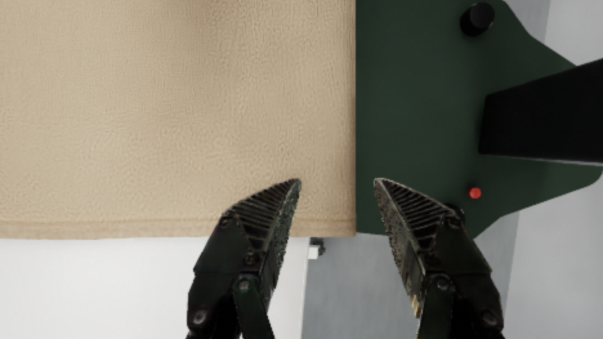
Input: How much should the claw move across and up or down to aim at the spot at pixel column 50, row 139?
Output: Shift it 0.204 m left and 0.018 m up.
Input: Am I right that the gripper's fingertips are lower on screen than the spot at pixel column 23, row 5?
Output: Yes.
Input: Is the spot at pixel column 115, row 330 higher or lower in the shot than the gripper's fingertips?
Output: The spot at pixel column 115, row 330 is lower in the shot.
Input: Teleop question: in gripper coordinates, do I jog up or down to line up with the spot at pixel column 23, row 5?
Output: Move up.
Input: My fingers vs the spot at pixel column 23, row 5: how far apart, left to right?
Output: 0.216 m left, roughly.
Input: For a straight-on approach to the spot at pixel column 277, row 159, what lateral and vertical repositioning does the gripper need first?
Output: Approximately 0.042 m left and 0.005 m up.
